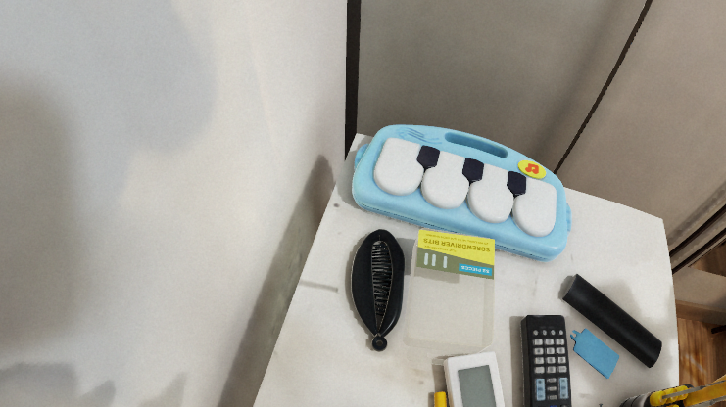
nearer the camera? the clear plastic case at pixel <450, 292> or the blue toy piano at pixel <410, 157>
Pretty sure it's the clear plastic case.
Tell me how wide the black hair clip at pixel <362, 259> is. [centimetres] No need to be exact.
5 centimetres
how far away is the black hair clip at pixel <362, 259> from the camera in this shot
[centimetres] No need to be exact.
Around 40 centimetres.
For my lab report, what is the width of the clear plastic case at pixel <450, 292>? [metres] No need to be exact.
Something like 0.09 metres.
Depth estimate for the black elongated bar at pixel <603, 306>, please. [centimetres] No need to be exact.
Approximately 37 centimetres.
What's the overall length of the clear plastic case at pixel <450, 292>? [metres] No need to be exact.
close to 0.13 metres
